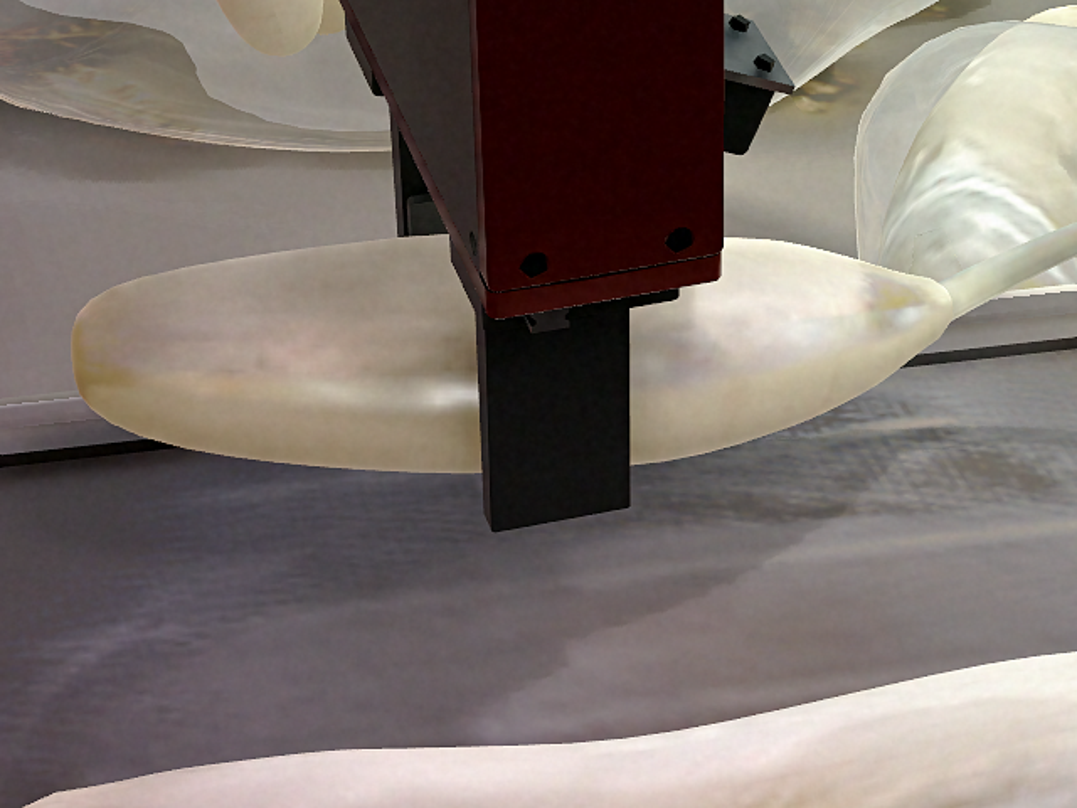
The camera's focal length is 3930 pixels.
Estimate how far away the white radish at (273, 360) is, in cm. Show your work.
True size ~ 4.1 cm
Opposite edges: (269, 252), (278, 462)
Size in pixels = sqrt((278 - 269)**2 + (462 - 252)**2) = 210 px
Distance from the camera = focal length * true size / size in pixels = 3930 * 4.1 / 210 = 76.7 cm
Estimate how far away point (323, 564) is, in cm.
81.3
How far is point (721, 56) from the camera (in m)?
0.68
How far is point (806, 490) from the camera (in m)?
0.84
